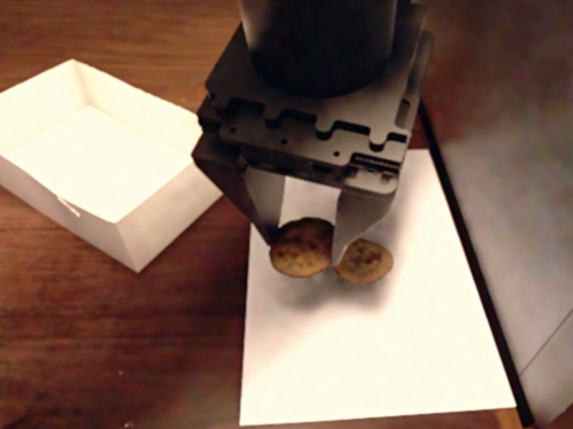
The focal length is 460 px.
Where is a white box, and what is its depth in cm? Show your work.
Position in the image: (36, 157)
Edge pixels: (52, 220), (135, 88)
Span in pixels = √((135 - 52)² + (220 - 88)²) = 156 px
True span ≈ 11.6 cm
Distance = focal length × true span / span in pixels = 460 × 11.6 / 156 = 34.2 cm
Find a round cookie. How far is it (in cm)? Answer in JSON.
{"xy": [303, 234], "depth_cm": 25.0}
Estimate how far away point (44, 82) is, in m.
0.373
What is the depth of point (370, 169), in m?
0.173
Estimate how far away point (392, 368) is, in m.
0.263
